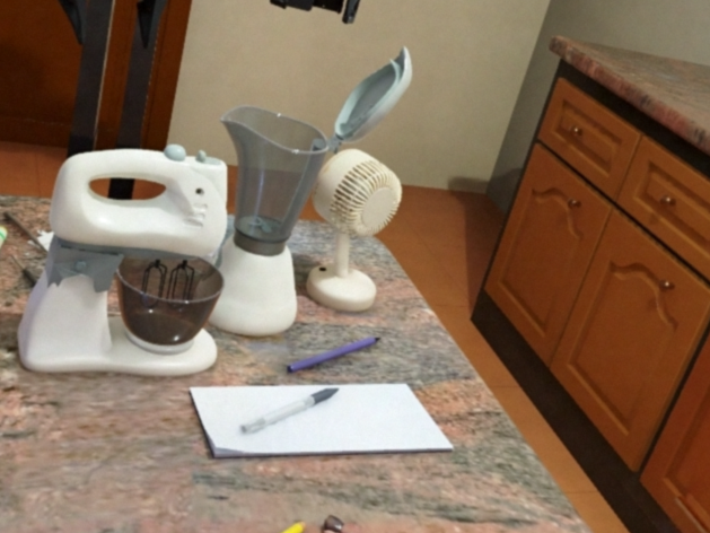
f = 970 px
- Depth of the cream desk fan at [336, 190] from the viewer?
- 104.9 centimeters.
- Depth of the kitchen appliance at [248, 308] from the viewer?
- 95.7 centimeters.
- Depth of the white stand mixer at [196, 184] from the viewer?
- 81.8 centimeters.
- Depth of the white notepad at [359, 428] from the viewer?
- 86.6 centimeters.
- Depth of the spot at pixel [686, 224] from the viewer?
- 216.7 centimeters.
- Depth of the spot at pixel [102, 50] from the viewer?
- 194.3 centimeters.
